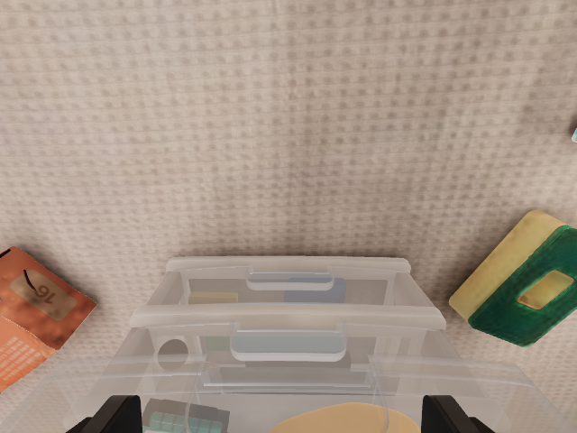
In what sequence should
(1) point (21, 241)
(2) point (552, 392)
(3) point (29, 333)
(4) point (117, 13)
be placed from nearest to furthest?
1. (4) point (117, 13)
2. (3) point (29, 333)
3. (1) point (21, 241)
4. (2) point (552, 392)

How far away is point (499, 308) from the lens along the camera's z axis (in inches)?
9.17

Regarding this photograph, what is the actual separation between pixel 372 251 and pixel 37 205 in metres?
0.28

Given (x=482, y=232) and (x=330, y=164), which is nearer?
(x=330, y=164)

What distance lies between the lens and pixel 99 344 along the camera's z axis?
30.0 centimetres

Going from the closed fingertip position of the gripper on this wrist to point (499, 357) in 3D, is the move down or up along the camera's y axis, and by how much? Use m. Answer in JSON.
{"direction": "down", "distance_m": 0.093}

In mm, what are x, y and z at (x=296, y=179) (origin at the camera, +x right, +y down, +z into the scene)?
(6, -28, 219)

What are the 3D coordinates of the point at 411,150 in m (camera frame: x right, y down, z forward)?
(0.090, -0.049, 0.208)

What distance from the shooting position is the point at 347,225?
0.24 m

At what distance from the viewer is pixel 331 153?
20.9 cm

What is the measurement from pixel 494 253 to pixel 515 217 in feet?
0.11

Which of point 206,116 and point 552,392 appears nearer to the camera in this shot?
point 206,116

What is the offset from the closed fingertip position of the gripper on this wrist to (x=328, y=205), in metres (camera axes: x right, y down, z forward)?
(0.034, -0.071, 0.136)

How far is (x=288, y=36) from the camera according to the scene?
0.583ft

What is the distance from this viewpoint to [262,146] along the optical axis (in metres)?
0.21

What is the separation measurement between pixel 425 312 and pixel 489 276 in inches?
3.70

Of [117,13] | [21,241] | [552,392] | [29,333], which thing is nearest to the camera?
[117,13]

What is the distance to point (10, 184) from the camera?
0.721 ft

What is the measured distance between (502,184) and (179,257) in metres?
0.27

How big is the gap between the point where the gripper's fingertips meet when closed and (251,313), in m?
0.10

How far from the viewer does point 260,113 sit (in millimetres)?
198

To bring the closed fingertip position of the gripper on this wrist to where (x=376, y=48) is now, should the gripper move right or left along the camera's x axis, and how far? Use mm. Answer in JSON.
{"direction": "right", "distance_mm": 58}

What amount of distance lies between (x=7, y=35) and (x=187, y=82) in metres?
0.11

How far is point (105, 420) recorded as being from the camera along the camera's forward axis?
7.3 centimetres

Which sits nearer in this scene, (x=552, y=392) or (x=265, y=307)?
(x=265, y=307)

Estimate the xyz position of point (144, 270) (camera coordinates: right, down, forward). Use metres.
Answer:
(-0.130, 0.048, 0.256)

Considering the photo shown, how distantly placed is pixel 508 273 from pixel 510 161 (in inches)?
3.49
